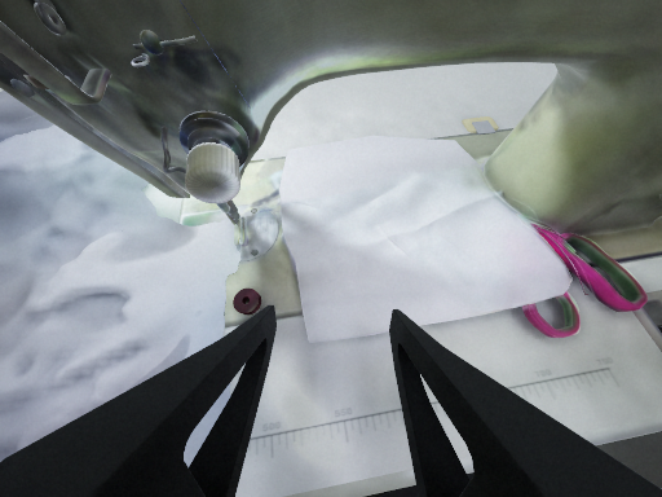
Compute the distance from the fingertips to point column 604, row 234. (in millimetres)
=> 287 mm.
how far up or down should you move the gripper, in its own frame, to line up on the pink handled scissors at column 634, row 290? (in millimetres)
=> Down: 33 mm.
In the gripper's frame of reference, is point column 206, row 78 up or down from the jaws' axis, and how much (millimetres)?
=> Up: 95 mm.
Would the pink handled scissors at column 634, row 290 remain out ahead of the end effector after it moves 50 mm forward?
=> Yes.
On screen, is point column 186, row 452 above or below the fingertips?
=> Below.
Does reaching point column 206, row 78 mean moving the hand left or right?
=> Left.
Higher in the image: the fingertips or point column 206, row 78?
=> Point column 206, row 78.
